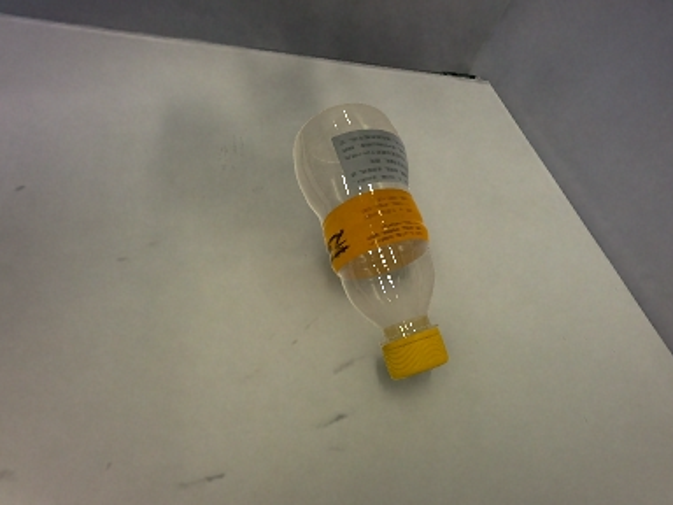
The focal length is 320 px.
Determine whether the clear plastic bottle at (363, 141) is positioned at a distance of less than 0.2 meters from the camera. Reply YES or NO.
YES
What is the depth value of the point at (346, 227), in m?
Roughly 0.16 meters from the viewpoint.
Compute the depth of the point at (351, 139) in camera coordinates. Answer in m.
Looks like 0.17 meters.
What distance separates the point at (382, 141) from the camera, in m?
Close to 0.17 meters.
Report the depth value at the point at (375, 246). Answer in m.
The camera is 0.15 meters from the point at (375, 246).
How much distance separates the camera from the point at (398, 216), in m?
0.16 meters, roughly.
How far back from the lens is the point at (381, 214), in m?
It's about 0.16 meters away.
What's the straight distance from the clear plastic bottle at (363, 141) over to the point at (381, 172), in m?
About 0.02 meters.
